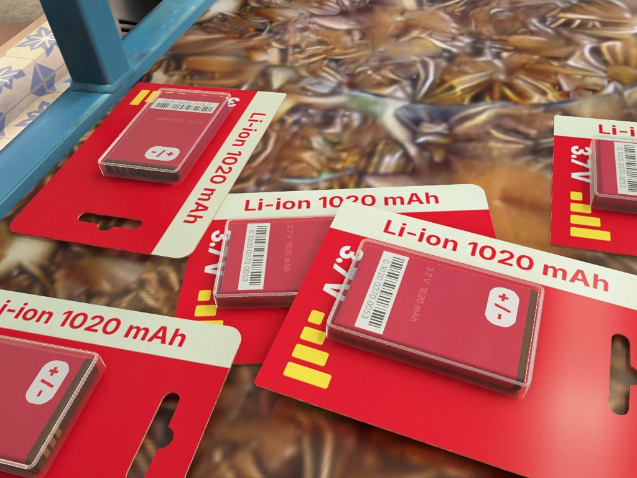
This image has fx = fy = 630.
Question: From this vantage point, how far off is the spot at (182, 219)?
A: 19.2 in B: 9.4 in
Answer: B

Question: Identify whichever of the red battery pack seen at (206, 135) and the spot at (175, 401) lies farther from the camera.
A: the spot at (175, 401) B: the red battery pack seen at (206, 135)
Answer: B

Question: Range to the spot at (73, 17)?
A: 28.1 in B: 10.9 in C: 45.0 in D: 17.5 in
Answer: B

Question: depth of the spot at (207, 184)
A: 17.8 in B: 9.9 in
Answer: B

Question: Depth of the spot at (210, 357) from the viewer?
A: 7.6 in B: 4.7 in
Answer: A

